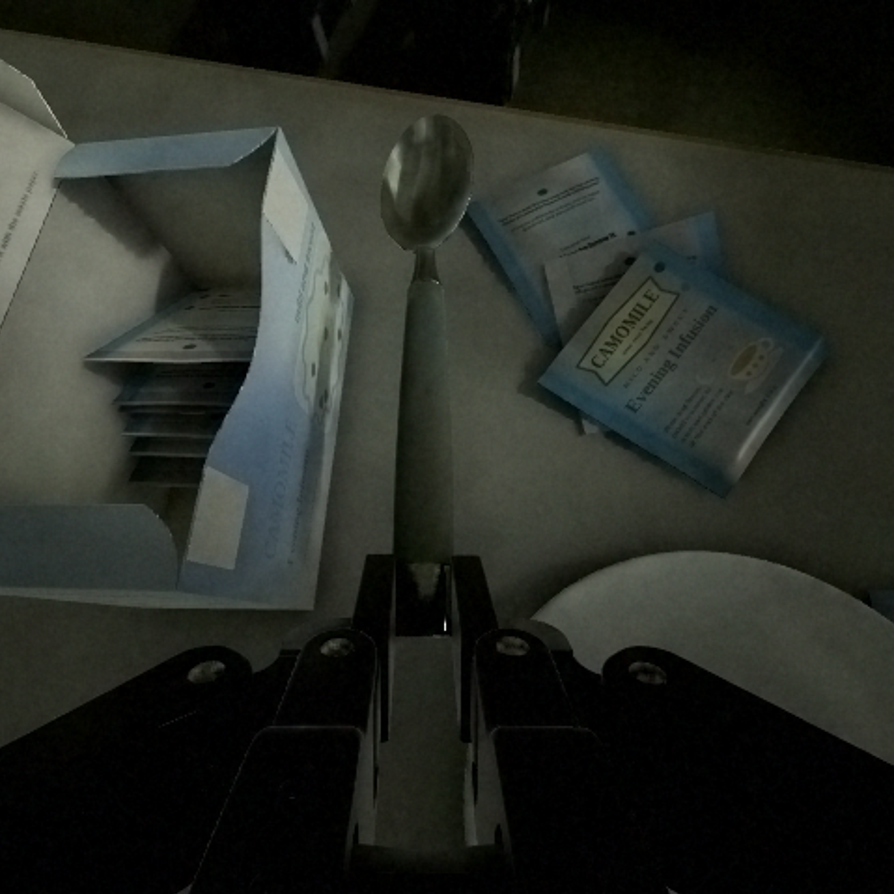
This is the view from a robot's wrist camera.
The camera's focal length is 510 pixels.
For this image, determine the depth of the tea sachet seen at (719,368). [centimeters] 18.0 centimeters.
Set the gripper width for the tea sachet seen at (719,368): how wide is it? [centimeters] 7.3 centimeters.
